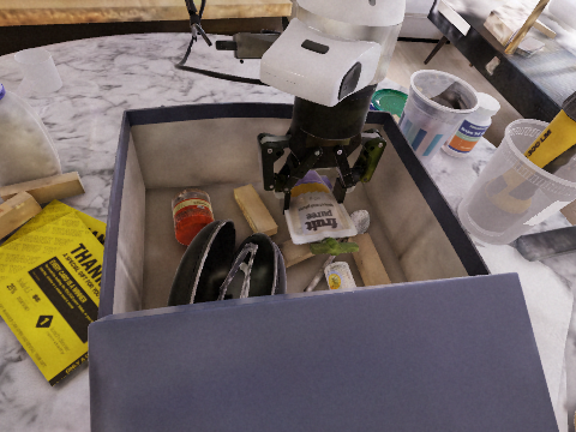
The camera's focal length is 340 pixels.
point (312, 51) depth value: 25 cm
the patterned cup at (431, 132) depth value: 47 cm
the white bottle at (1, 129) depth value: 34 cm
